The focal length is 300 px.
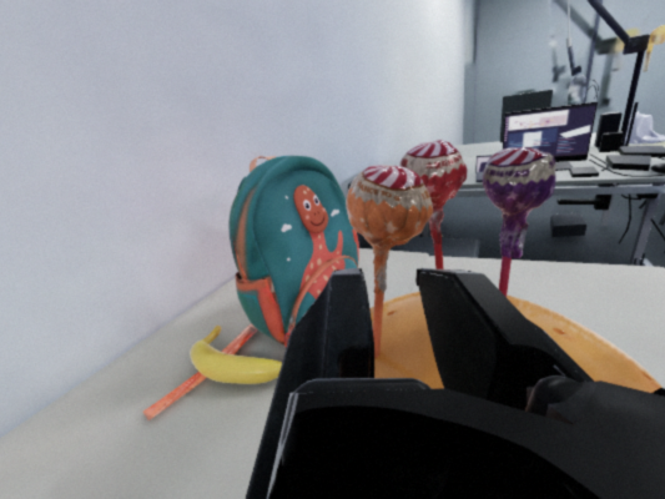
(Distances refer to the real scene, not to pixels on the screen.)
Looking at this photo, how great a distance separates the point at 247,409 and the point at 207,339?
14.8 cm

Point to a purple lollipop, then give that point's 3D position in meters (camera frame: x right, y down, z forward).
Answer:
(515,184), at (0.070, -0.025, 0.108)

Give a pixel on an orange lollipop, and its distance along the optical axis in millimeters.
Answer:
[406,207], 86 millimeters

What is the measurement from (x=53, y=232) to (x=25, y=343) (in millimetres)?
153

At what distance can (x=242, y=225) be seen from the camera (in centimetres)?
40.1

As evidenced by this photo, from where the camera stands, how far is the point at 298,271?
0.44m

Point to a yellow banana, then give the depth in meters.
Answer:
(207, 359), 0.418 meters

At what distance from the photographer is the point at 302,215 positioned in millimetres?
449

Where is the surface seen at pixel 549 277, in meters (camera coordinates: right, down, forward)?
(0.399, 0.051, 0.519)

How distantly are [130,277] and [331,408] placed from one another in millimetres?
622

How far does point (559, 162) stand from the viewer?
146.2 cm

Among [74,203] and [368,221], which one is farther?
[74,203]

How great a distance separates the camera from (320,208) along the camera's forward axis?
0.48 m

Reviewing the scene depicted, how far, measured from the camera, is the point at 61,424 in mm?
407

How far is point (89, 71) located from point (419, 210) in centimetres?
59.8

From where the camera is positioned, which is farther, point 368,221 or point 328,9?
point 328,9

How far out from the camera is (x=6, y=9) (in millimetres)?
390

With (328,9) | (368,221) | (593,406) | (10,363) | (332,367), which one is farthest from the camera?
(328,9)

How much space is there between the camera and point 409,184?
0.287 feet

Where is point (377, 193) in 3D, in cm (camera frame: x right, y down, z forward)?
(1.4, -1.7, 8.7)
